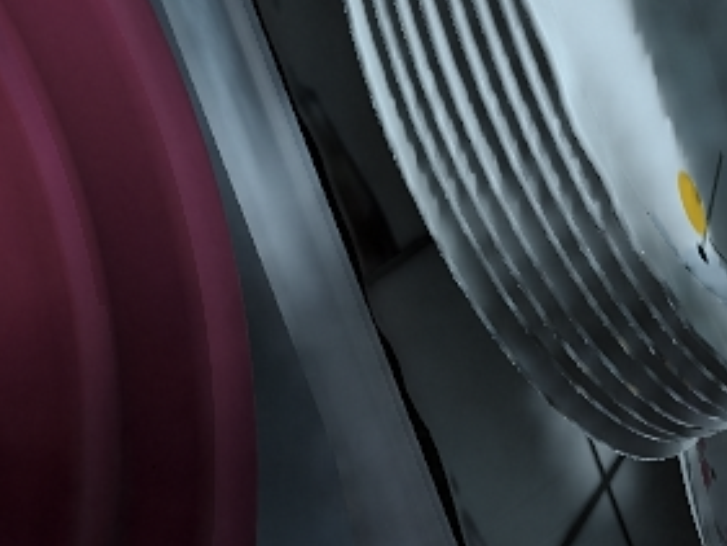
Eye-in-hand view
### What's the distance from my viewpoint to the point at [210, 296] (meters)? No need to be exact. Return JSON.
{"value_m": 0.25}

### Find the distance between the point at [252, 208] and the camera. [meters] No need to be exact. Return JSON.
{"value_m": 0.27}

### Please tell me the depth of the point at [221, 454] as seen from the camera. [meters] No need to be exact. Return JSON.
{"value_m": 0.24}

